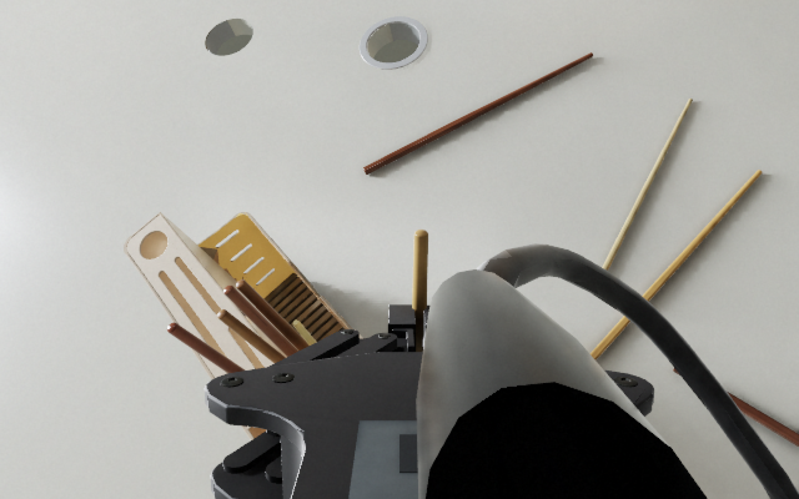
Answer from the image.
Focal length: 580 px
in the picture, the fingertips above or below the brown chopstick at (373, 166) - below
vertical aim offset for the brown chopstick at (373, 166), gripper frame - up: 3.4 cm
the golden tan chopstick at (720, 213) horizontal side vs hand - right
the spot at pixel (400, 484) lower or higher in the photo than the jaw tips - lower
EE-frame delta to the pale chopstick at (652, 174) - right: 21.0 cm, up: 3.0 cm, forward: 31.7 cm
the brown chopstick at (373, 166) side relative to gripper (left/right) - left
